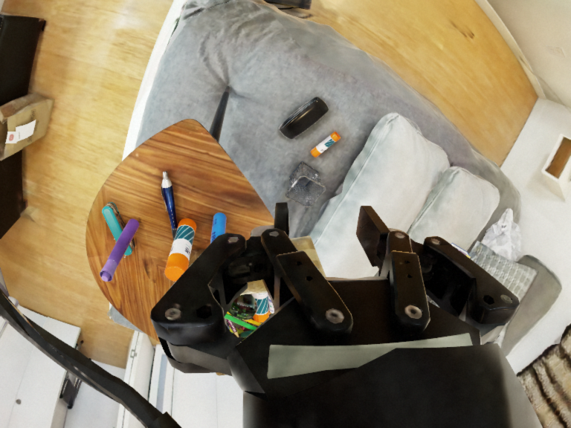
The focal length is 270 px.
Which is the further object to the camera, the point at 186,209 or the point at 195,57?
the point at 195,57

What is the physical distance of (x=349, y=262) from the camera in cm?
86.9

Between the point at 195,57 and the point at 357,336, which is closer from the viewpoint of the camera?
the point at 357,336

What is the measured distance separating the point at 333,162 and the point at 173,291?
84.0cm

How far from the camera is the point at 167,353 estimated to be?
0.262 ft

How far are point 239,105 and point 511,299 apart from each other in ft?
2.602

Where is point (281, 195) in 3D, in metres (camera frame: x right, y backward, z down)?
(-0.014, -0.933, -0.065)

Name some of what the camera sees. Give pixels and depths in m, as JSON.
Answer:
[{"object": "purple marker", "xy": [127, 235], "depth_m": 0.330}, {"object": "orange glue stick", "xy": [181, 243], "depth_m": 0.329}, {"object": "paper bag", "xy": [29, 115], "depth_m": 0.805}, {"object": "black case", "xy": [314, 106], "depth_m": 0.725}, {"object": "mesh pen holder", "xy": [301, 178], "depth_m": 0.919}]

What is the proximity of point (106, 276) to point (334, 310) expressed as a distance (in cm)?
29.9

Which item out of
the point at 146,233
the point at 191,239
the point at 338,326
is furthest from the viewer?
the point at 146,233

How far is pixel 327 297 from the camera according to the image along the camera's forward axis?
0.079 m

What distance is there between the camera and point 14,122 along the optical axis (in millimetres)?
712

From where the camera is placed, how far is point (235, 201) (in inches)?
14.81

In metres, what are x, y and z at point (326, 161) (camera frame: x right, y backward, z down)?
(0.134, -0.875, -0.173)

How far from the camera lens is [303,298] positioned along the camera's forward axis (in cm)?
7.9

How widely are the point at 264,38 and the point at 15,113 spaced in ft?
3.977

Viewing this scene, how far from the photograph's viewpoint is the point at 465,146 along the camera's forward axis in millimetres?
966

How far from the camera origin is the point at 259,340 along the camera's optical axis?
0.232 feet
